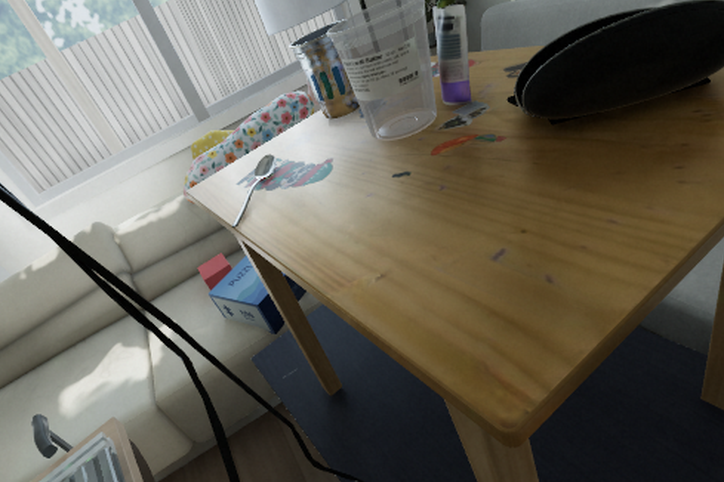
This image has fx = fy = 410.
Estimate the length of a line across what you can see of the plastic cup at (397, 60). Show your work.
Real span ≈ 16.7 cm
Edge pixels: (373, 6), (427, 126)
Span in pixels = sqrt((427 - 373)^2 + (126 - 6)^2) = 132 px
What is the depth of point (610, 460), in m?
0.630
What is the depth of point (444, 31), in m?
0.496
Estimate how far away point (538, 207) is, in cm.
31.7
